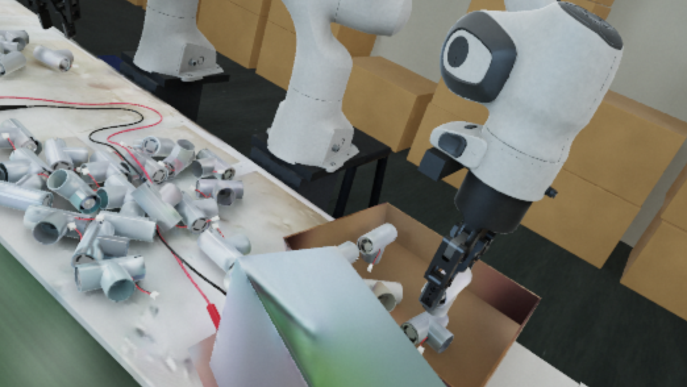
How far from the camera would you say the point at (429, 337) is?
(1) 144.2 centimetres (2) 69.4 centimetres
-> (2)
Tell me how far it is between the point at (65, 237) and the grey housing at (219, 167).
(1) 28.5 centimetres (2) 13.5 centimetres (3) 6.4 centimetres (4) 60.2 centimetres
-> (1)
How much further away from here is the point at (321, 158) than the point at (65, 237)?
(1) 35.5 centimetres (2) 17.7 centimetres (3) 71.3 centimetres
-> (1)
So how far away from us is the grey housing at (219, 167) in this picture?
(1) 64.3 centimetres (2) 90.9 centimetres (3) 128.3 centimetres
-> (2)
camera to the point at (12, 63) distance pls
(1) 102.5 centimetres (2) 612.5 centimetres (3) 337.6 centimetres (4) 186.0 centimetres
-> (1)
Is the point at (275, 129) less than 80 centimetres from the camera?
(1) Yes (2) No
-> (2)
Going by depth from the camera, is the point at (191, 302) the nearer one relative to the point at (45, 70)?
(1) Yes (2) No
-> (1)
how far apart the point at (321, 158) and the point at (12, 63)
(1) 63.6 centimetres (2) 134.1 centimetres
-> (1)
